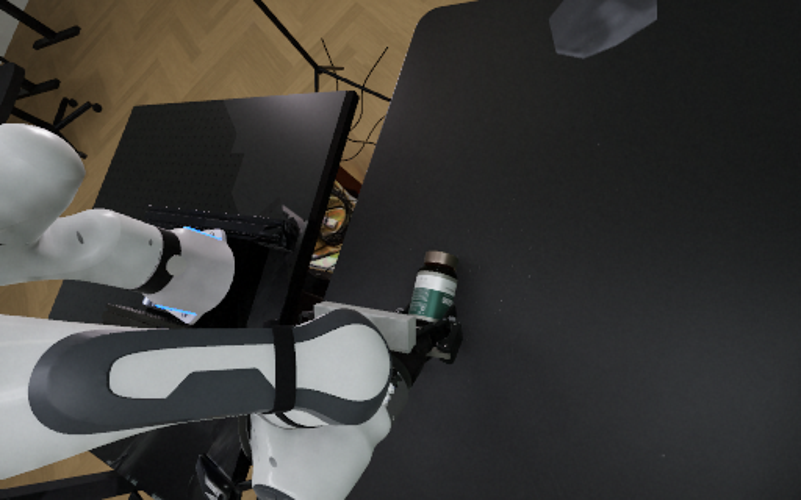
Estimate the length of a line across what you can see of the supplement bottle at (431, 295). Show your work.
Actual span ≈ 6.2 cm
Endpoints: (413, 291), (453, 300)
Span in pixels = √((453 - 413)² + (300 - 291)²) = 41 px
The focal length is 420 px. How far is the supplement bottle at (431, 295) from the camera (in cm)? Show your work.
Depth = focal length × actual span / span in pixels = 420 × 6.2 / 41 = 63.5 cm
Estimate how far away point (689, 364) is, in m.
0.532
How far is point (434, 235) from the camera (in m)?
0.733
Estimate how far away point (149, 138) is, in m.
1.159
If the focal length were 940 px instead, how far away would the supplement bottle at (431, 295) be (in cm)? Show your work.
Depth = focal length × actual span / span in pixels = 940 × 6.2 / 41 = 142.1 cm
